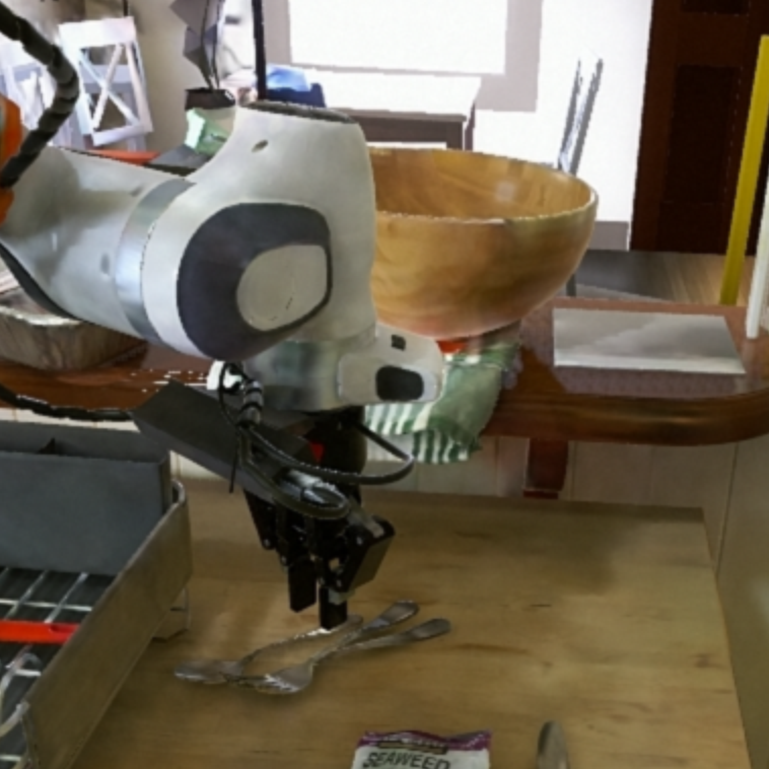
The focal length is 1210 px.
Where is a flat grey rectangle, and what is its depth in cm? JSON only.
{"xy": [660, 343], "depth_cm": 111.2}
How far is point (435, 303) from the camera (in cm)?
99.6
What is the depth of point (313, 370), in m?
0.75
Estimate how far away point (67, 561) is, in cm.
92.0
